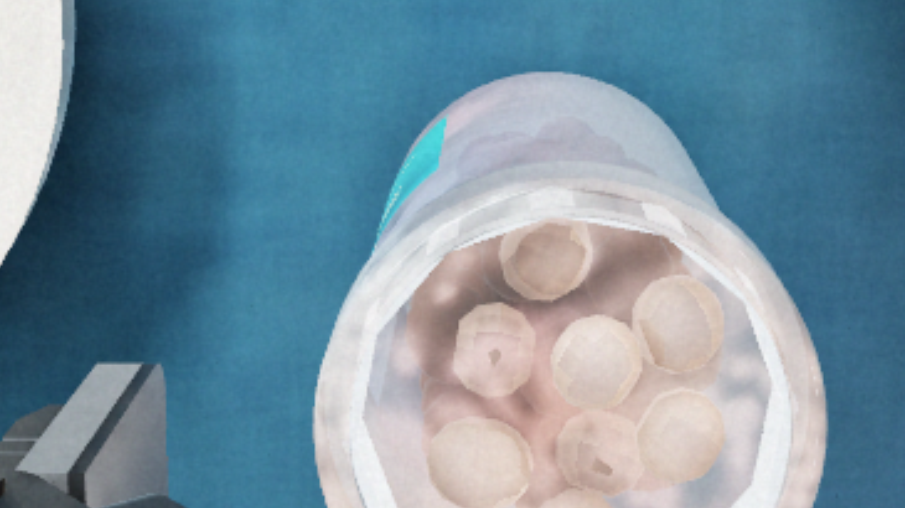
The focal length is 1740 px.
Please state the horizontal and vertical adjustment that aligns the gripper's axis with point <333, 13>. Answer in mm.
Go 33 mm to the left and 39 mm up.
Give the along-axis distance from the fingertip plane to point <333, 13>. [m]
0.092 m from the fingertips.
